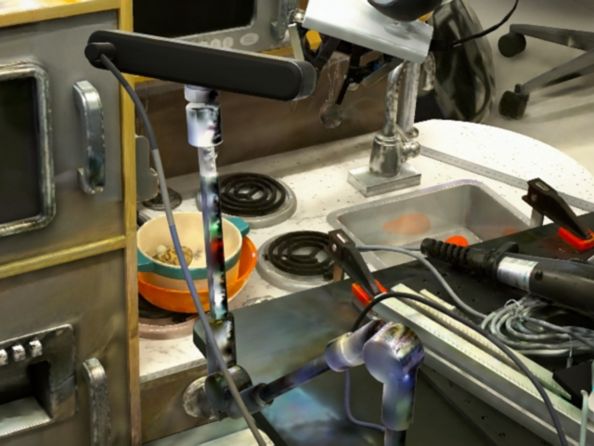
the spot at pixel x=448, y=428 vs the metal ruler @ x=427, y=150, which is further away
[A] the metal ruler @ x=427, y=150 [B] the spot at pixel x=448, y=428
Answer: [A] the metal ruler @ x=427, y=150
Quick one: the grey chair @ x=578, y=64 or the spot at pixel x=167, y=132, which is farther out from the camera?
[A] the spot at pixel x=167, y=132 [B] the grey chair @ x=578, y=64
Answer: [B] the grey chair @ x=578, y=64
How much extra distance from the camera does the spot at pixel x=65, y=314 have compared with the spot at pixel x=409, y=440?
[A] 0.19 m [B] 0.41 m
Answer: [A] 0.19 m
Which one is farther, camera-wise: the spot at pixel x=562, y=124 or the spot at pixel x=303, y=418?
[A] the spot at pixel x=303, y=418 [B] the spot at pixel x=562, y=124
Answer: [B] the spot at pixel x=562, y=124
What's the depth to the spot at pixel x=19, y=377?
[A] 1.39 m [B] 0.94 m
Answer: [A] 1.39 m
Please give distance of the spot at pixel x=167, y=132 from the grey chair @ x=578, y=64.
[A] 3.51 m [B] 6.86 m [C] 1.79 m
Answer: [C] 1.79 m
